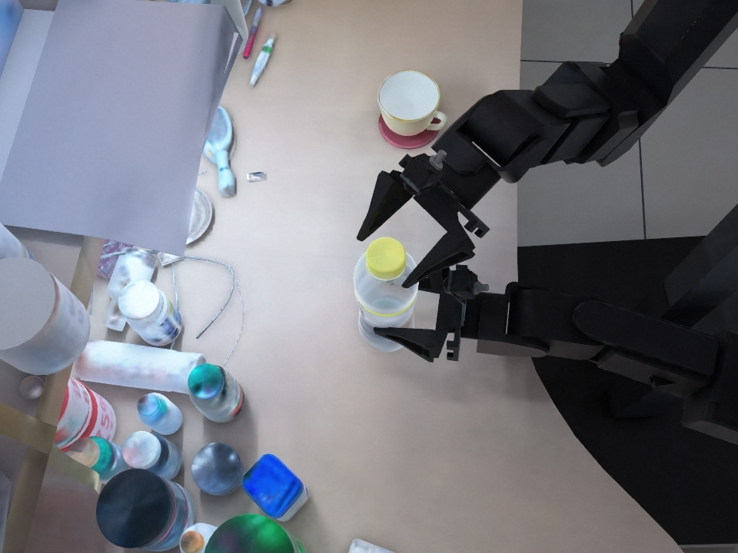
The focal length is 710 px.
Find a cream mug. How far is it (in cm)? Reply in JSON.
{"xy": [405, 91], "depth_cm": 107.1}
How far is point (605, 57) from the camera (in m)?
1.98
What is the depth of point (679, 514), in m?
1.29
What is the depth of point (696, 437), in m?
1.34
